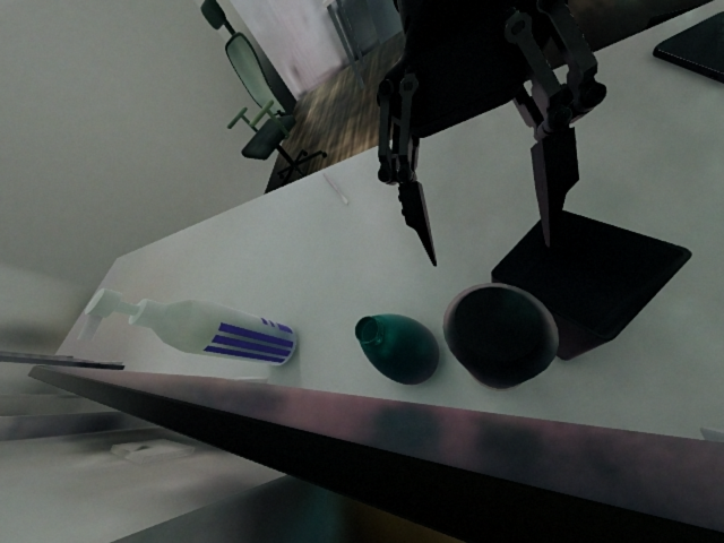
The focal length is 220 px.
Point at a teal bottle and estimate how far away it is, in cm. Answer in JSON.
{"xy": [408, 344], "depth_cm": 22.2}
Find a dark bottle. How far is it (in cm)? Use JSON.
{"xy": [515, 350], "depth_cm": 9.7}
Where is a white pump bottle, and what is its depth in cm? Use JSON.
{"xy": [246, 337], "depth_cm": 32.3}
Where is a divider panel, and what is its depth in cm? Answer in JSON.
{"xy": [306, 437], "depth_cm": 7.1}
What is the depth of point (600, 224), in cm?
17.9
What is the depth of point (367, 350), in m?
0.211
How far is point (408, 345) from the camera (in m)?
0.222
